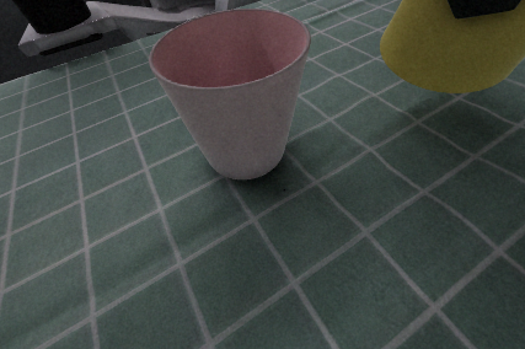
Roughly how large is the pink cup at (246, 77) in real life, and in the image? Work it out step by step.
Actual size ≈ 8.7 cm
Edge pixels: (207, 13), (286, 142)
Size in the image = √((286 − 207)² + (142 − 13)²) = 151 px
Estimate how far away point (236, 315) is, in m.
0.112
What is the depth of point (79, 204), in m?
0.164
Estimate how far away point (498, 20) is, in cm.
10.6
